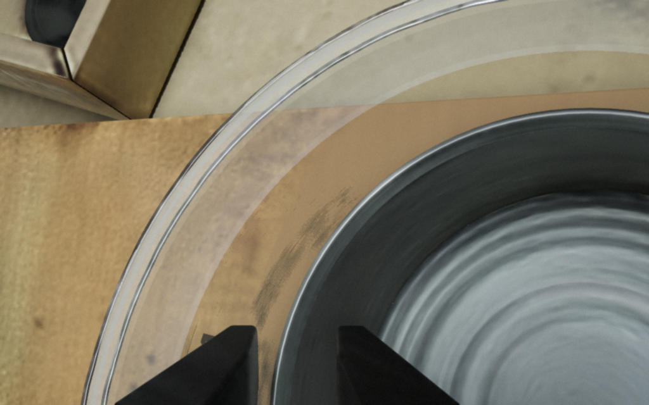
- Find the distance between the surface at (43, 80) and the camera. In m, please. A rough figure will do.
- It's roughly 0.21 m from the lens.
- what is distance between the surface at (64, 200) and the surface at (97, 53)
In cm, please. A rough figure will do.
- Estimated: 4 cm.
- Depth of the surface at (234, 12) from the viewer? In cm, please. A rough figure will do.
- About 22 cm.
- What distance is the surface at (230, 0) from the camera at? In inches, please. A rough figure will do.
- 9 in.
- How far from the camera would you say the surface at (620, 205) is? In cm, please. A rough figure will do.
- 14 cm from the camera.
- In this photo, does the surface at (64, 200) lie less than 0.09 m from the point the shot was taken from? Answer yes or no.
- no
